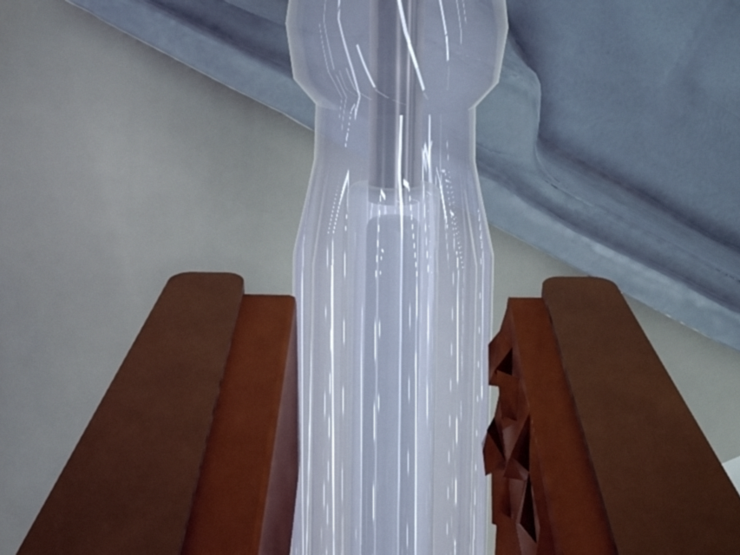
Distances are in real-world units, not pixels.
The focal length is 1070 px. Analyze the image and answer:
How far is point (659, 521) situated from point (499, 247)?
0.273 ft

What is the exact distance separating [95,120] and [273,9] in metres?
0.030

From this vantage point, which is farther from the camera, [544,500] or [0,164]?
[0,164]

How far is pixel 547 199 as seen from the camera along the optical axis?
0.102 metres

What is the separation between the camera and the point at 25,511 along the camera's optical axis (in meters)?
0.137

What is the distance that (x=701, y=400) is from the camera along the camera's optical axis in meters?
0.132

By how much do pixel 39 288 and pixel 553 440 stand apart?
9.1 centimetres

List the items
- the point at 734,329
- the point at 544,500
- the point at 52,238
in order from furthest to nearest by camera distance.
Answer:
the point at 52,238 → the point at 734,329 → the point at 544,500

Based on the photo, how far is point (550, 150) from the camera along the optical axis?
4.49 inches

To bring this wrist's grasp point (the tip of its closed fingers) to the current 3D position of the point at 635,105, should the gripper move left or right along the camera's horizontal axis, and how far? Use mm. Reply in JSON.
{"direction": "right", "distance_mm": 27}

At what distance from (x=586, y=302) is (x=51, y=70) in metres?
0.080

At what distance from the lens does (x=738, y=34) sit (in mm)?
113

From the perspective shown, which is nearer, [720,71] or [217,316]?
[217,316]

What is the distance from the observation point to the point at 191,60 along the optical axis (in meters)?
0.094

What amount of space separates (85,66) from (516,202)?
0.052 meters

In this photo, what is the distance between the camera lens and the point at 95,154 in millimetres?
122

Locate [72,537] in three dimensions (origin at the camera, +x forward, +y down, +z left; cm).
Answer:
(4.2, 1.0, 1.2)

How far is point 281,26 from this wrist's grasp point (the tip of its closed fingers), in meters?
0.045

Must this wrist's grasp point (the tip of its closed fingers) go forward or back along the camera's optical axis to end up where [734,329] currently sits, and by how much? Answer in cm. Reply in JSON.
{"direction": "forward", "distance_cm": 3.8}

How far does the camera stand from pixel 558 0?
0.364 ft

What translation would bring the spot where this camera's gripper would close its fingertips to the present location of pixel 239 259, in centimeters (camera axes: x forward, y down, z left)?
(6.1, -0.8, 1.7)

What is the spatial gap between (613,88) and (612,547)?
0.080m

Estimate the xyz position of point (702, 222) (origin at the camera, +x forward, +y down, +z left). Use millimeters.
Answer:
(117, -6, -37)

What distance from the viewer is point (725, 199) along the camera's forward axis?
0.383ft

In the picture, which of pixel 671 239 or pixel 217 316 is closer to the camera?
pixel 217 316

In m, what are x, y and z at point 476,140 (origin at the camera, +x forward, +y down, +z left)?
(0.100, -0.013, -0.010)

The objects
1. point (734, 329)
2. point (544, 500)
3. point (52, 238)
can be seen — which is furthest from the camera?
point (52, 238)
